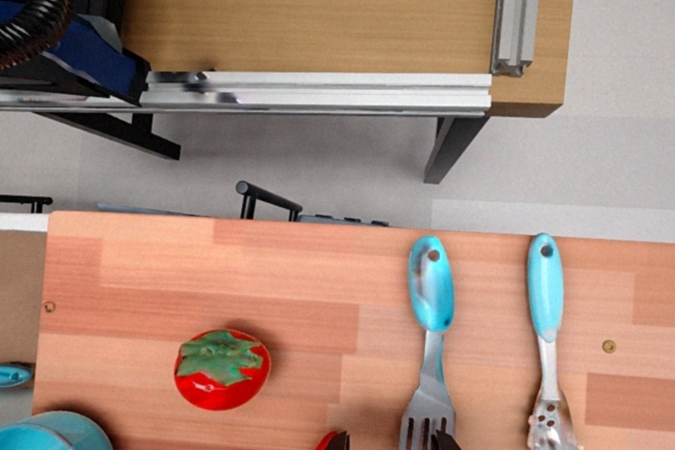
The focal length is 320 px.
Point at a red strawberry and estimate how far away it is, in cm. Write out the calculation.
Pixel: (235, 376)
Endpoints: (221, 329), (221, 410)
Size in pixels = 410 - 329 = 81 px
Physical size ~ 3.8 cm
Depth = focal length * physical size / size in pixels = 320 * 3.8 / 81 = 15.0 cm
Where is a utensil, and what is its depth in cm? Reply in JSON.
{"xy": [20, 376], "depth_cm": 28.5}
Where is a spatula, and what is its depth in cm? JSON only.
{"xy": [432, 403], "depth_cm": 18.0}
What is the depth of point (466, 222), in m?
0.71
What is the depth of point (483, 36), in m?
0.21
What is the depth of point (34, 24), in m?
0.09
